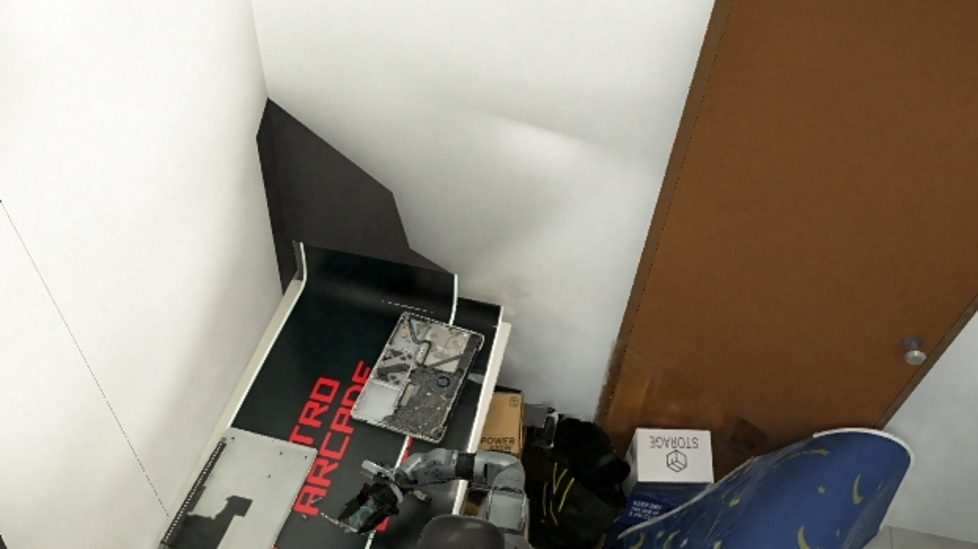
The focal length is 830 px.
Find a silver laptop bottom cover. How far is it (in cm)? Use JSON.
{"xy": [266, 482], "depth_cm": 184.7}
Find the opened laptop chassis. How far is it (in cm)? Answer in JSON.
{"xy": [419, 416], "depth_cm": 199.3}
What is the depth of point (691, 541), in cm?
232.0
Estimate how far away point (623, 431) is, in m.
2.633
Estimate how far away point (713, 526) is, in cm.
230.0
